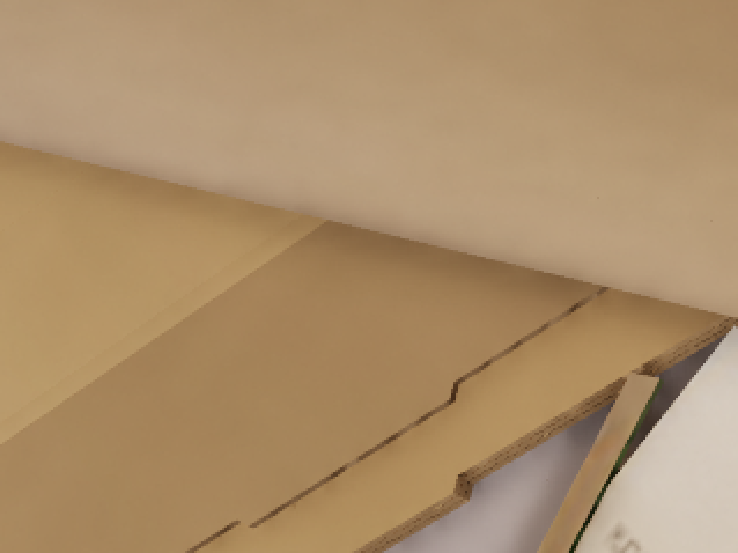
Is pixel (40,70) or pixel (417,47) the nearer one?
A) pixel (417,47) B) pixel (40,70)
A

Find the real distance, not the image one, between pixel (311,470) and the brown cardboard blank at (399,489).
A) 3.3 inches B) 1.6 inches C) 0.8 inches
C

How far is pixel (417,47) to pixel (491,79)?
0.4 inches

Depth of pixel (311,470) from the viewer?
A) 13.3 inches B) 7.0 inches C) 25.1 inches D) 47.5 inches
A

